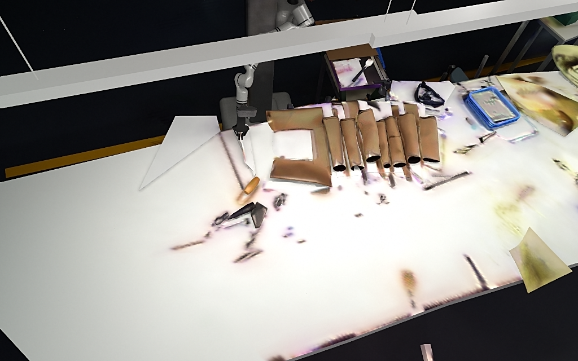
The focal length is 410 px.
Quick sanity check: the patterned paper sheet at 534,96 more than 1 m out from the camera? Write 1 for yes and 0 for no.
1
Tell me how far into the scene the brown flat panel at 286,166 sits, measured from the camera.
Roughly 2.23 m.
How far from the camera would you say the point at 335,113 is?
Close to 2.42 m.
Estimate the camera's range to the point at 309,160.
Depth: 2.28 m.
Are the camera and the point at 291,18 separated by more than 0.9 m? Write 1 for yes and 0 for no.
1
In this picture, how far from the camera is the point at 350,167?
Around 2.24 m.
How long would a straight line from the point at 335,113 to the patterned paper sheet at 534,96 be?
About 1.37 m apart.
